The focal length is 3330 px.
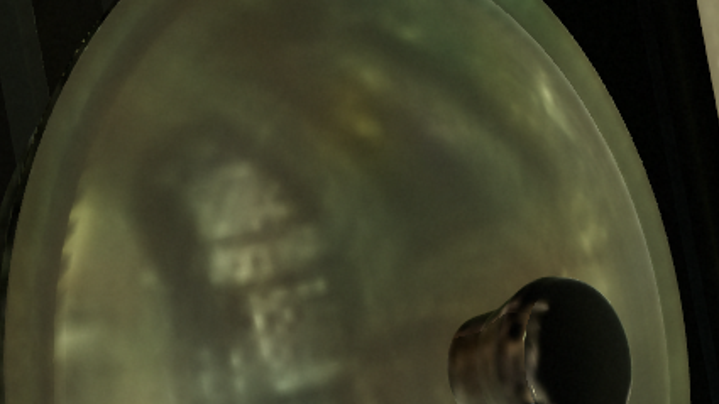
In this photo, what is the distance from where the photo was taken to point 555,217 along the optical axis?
3.075 ft

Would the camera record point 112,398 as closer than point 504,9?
Yes

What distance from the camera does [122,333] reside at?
0.838m

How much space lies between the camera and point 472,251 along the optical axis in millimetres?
905

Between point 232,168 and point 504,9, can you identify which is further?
point 504,9

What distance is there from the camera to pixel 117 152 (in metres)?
0.852

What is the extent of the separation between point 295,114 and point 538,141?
94 mm

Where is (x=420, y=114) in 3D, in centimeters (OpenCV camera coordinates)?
(1.7, -2.4, 90.4)

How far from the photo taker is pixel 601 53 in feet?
3.559

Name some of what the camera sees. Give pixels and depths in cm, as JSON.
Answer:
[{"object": "pan lid", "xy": [252, 186], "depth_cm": 86.1}]

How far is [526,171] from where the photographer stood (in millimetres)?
931

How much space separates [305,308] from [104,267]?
0.056m

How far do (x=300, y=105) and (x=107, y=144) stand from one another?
0.056m

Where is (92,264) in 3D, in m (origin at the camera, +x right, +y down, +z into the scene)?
(-0.067, 0.016, 0.841)

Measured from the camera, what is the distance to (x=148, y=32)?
2.866ft

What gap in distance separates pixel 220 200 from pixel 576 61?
0.588 feet

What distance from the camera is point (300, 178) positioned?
87.0 centimetres
